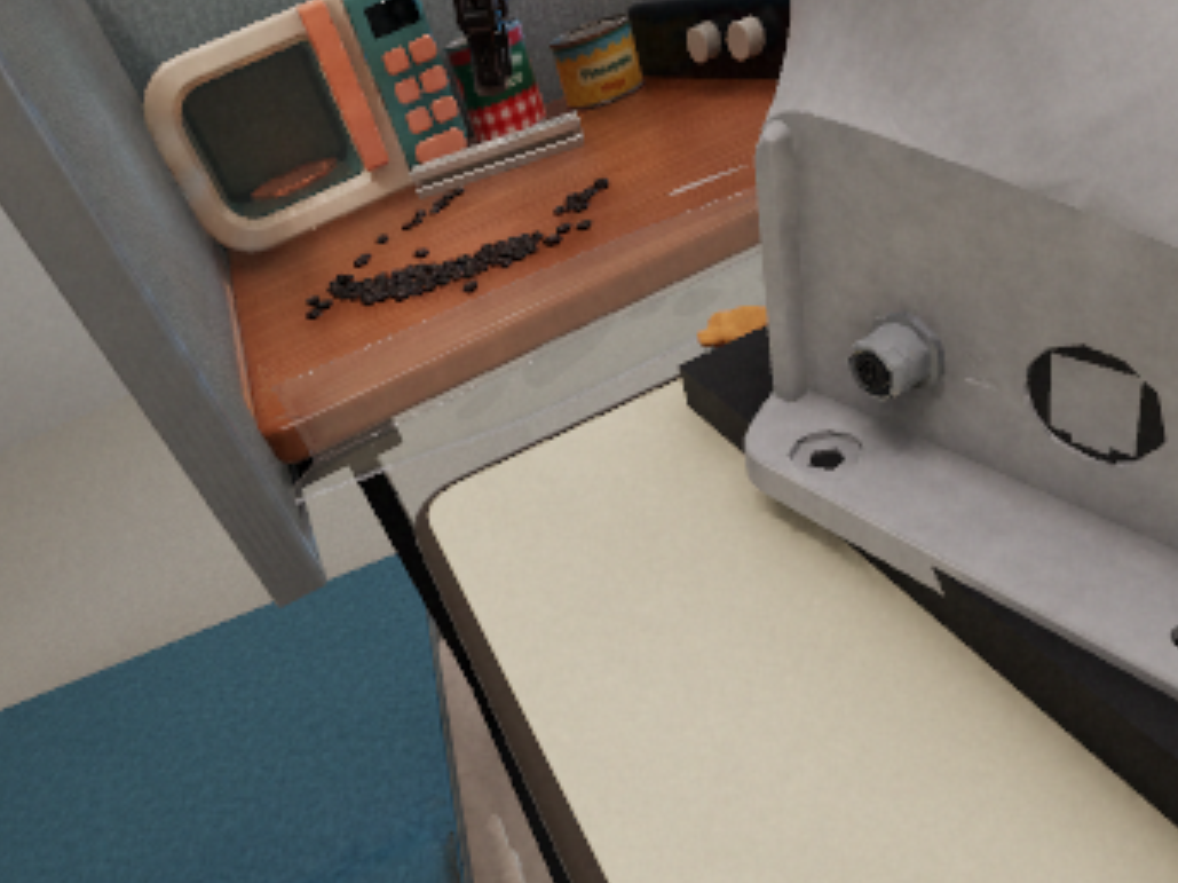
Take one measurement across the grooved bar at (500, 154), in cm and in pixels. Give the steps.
Physical span ≈ 13.1 cm
Edge pixels: (416, 183), (580, 128)
Apparent span = sqrt((580 - 416)^2 + (183 - 128)^2) = 173 px
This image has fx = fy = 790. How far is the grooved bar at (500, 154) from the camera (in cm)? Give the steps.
Distance from the camera = focal length * physical span / apparent span = 790 * 13.1 / 173 = 59.8 cm
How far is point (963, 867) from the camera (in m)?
0.132
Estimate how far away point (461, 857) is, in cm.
91.6
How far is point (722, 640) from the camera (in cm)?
18.5
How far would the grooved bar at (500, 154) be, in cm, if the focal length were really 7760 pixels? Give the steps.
Distance from the camera = focal length * physical span / apparent span = 7760 * 13.1 / 173 = 587.6 cm
